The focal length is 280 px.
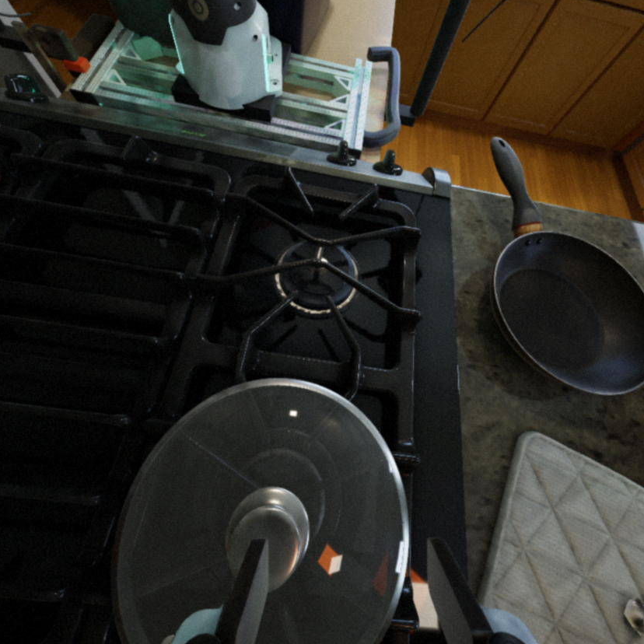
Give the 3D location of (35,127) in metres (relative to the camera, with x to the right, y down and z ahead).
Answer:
(-0.369, -0.253, 0.374)

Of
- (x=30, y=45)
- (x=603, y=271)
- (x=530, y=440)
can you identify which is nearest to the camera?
(x=530, y=440)

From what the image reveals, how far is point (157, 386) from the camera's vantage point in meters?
0.25

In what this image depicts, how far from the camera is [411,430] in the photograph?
25.7 centimetres

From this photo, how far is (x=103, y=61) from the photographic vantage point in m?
0.53

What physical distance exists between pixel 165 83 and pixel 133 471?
0.65m

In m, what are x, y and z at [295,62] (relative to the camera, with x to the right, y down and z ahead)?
(-0.050, -0.537, 0.565)

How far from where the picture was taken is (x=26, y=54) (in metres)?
0.82

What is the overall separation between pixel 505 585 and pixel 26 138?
0.67 meters

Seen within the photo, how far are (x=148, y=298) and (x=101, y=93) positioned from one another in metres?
0.45

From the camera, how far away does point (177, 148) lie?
0.38 metres

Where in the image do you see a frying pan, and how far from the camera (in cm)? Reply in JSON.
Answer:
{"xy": [538, 304], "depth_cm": 34.4}

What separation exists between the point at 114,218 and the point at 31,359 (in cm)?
14.4

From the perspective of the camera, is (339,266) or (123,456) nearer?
(123,456)

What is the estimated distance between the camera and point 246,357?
24.6cm

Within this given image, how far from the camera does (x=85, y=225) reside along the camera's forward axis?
33.2 cm

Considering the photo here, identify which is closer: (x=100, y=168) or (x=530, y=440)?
(x=530, y=440)

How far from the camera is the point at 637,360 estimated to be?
0.30m
